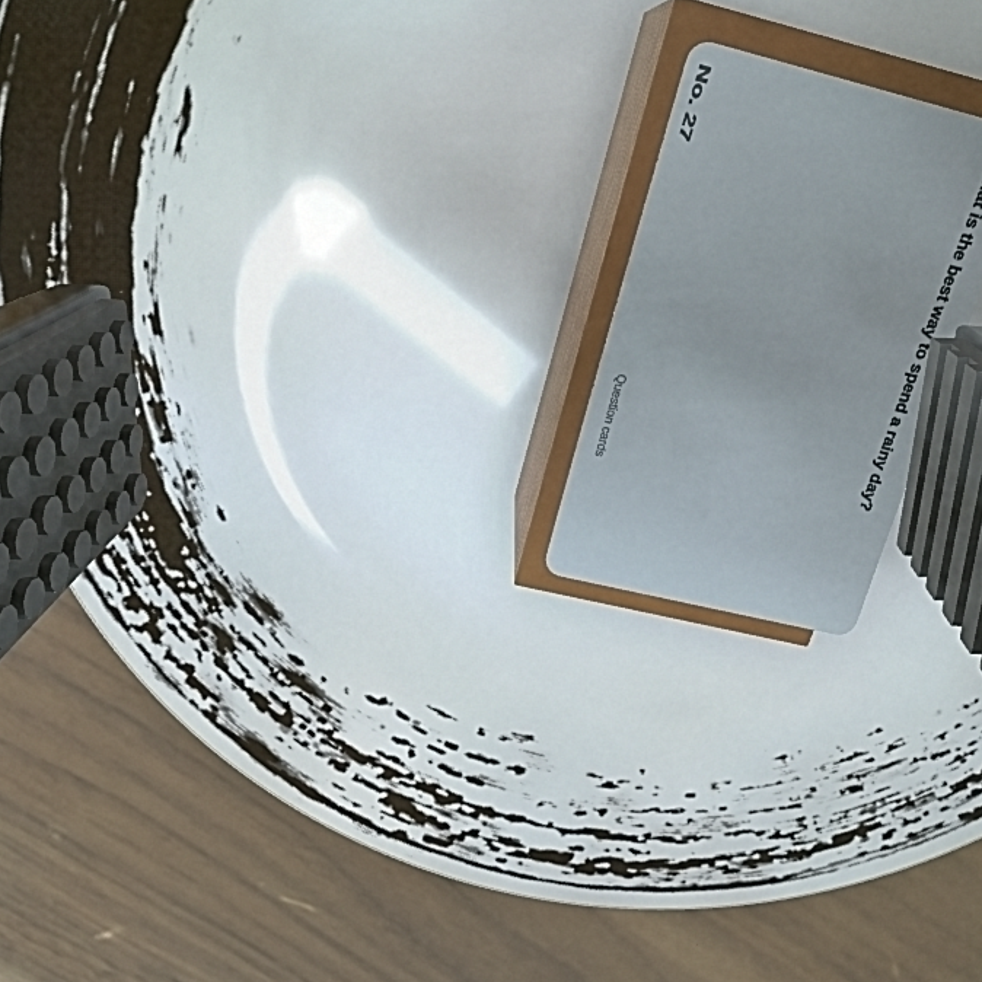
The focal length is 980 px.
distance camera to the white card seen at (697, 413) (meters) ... 0.156
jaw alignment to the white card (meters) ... 0.025 right and 0.020 down
